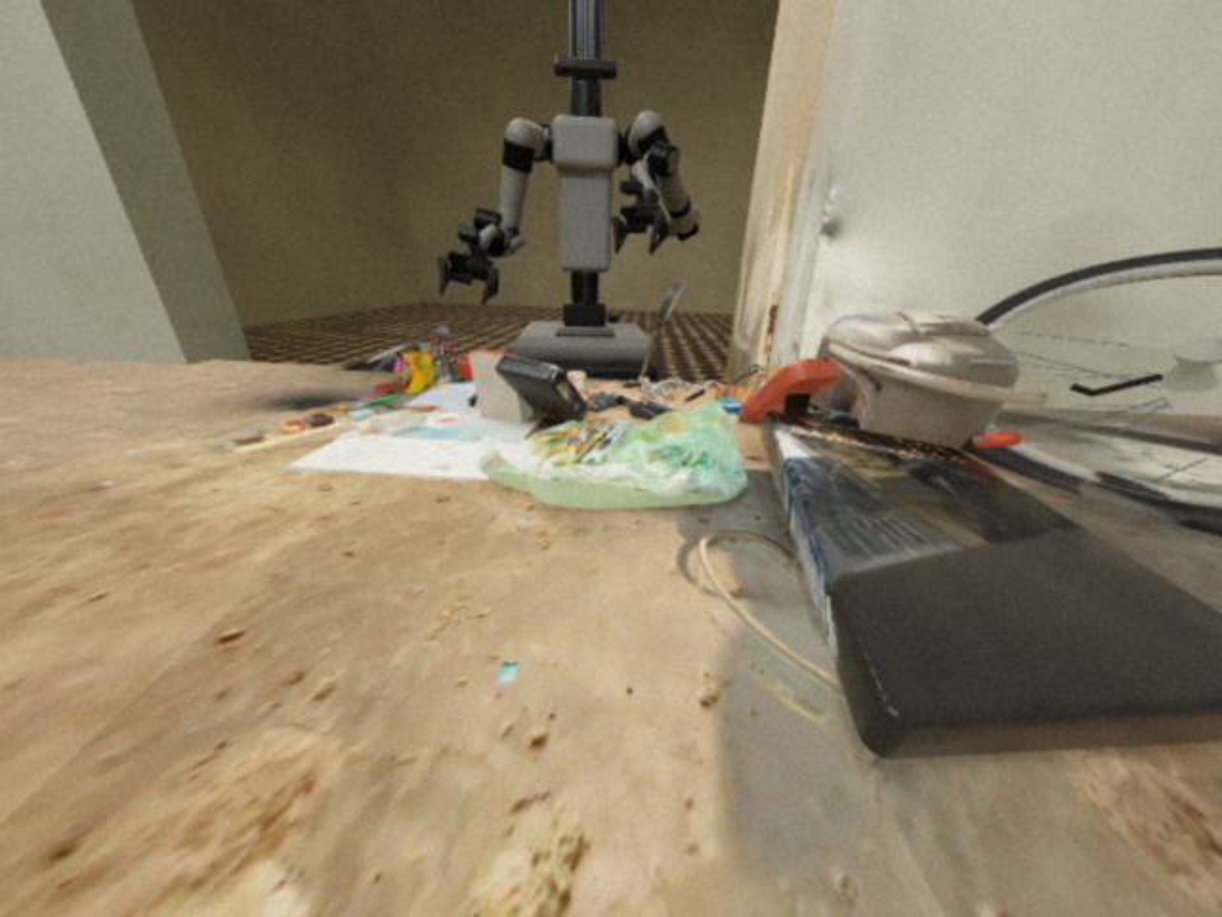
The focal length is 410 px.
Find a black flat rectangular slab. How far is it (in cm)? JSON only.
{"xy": [905, 616], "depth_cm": 28.4}
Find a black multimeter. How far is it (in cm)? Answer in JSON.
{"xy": [564, 396], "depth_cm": 67.0}
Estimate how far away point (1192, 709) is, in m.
0.244
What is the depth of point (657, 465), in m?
0.575
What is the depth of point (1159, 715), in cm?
24.1
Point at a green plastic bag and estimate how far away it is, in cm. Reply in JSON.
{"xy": [652, 474], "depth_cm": 54.8}
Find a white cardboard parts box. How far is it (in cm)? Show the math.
Pixel: (497, 398)
Edges: (469, 353), (514, 421)
Size in the image = √((514 − 469)² + (421 − 353)²) = 82 px
Real size ≈ 14.7 cm
Distance = focal length × real size / size in the image = 410 × 14.7 / 82 = 73.5 cm
